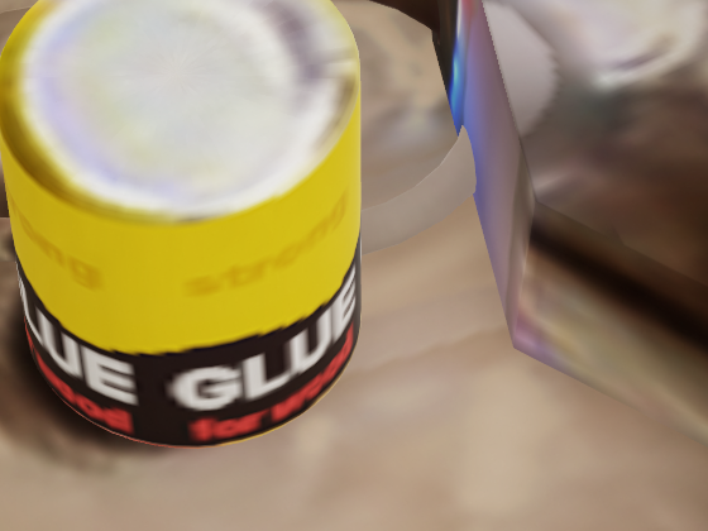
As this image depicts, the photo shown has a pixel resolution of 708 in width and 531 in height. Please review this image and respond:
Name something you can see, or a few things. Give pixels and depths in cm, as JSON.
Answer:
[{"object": "yellow can", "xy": [156, 199], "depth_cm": 58.2}]

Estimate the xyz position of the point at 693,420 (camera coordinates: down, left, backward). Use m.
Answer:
(0.038, -0.083, -0.632)

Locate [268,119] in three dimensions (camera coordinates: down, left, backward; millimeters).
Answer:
(-34, 20, -594)

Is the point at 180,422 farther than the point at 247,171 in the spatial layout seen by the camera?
Yes

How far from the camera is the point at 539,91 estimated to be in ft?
2.098

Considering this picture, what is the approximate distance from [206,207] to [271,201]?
15 mm

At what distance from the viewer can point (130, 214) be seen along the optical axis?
0.580m

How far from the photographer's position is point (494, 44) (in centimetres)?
65.1

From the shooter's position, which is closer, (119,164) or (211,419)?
(119,164)

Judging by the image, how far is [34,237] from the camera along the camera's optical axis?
1.994ft

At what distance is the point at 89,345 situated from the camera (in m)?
0.622

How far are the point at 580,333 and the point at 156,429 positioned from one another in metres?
0.107

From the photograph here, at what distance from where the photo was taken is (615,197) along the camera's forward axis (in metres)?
0.614

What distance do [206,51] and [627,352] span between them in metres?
0.126

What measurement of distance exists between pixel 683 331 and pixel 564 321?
38 mm

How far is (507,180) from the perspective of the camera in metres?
0.647

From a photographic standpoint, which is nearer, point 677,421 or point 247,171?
point 247,171

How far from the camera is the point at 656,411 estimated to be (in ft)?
2.098
